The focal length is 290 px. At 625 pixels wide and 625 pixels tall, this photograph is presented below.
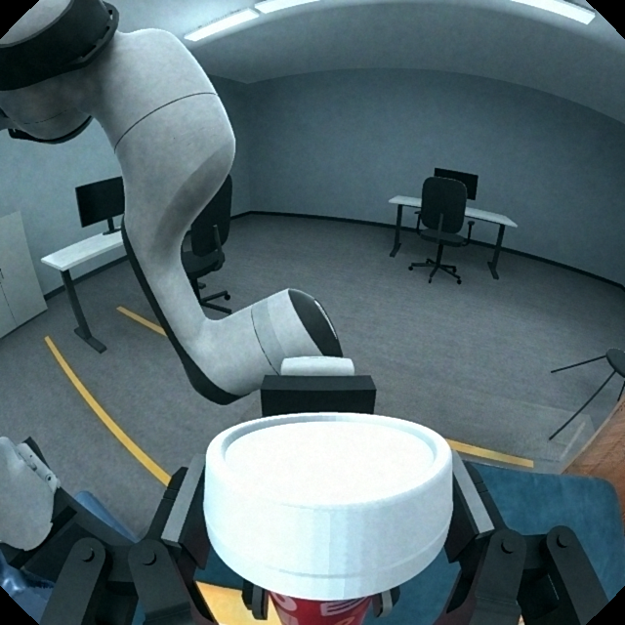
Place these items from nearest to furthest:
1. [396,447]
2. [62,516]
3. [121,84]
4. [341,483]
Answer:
[341,483] < [396,447] < [121,84] < [62,516]

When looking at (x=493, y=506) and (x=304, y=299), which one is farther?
(x=304, y=299)

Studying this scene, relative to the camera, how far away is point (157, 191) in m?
0.193

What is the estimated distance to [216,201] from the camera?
69.28 inches

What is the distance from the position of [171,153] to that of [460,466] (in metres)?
0.254

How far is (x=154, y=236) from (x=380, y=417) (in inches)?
8.94

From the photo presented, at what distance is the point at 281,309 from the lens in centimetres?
29.0

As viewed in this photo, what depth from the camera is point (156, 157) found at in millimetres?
175

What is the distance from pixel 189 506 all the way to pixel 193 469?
15mm

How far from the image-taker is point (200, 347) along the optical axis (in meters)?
0.290

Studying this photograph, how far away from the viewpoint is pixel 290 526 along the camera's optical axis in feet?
0.145

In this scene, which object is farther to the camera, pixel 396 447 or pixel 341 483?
pixel 396 447

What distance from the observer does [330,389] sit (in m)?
0.214

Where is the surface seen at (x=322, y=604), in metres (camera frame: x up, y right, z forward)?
(-0.134, 0.005, 0.083)

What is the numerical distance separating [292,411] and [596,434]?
1.076 m

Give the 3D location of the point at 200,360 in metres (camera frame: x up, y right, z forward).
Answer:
(-0.052, -0.121, 0.289)

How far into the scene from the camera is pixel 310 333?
0.285 m
